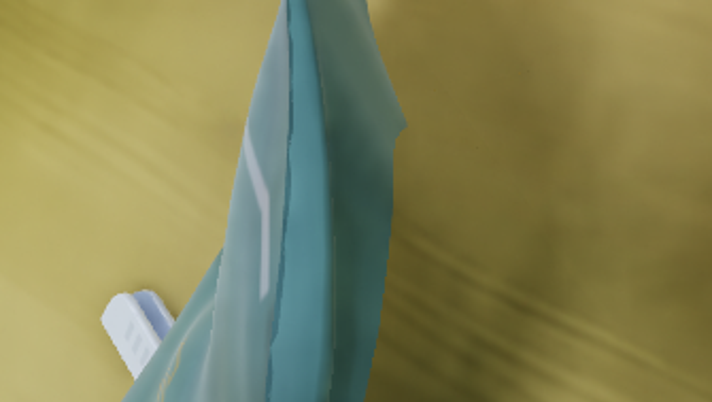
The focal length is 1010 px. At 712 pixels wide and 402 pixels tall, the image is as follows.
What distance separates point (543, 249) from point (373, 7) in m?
0.080

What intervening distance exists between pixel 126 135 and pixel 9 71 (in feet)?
0.226

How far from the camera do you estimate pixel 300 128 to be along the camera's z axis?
4.03 inches

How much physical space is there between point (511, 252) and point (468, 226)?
0.042 ft

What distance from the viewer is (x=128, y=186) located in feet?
1.034

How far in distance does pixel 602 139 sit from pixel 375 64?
0.366 feet

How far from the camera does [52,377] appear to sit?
0.328 metres

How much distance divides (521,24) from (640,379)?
0.086m

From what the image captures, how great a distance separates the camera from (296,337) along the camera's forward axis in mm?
97

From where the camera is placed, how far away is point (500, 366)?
23.9 centimetres

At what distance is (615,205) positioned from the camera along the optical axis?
227mm

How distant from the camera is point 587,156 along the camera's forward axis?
23.2 centimetres

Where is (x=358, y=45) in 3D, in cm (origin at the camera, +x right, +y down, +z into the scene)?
(0.0, -1.9, 12.7)

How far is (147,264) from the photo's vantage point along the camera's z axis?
307mm

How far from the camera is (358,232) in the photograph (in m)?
0.105

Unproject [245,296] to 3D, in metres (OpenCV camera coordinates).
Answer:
(-0.012, 0.011, 0.111)

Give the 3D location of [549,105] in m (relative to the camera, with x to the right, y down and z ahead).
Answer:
(0.044, -0.022, 0.238)
